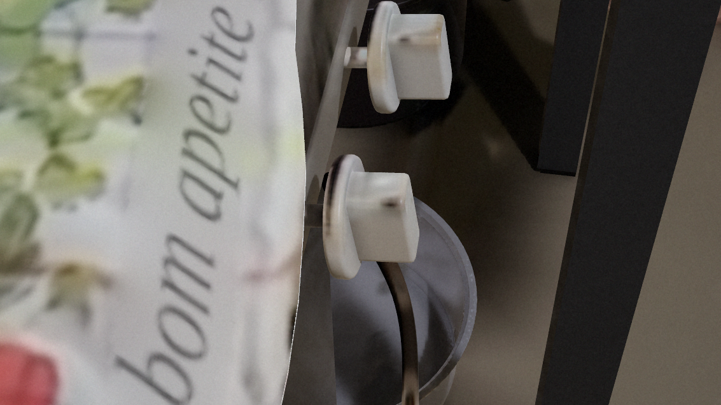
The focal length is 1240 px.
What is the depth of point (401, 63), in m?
0.404
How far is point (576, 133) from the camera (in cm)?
129.1
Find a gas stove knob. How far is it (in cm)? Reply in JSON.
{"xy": [364, 205], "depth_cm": 35.4}
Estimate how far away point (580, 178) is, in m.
0.678
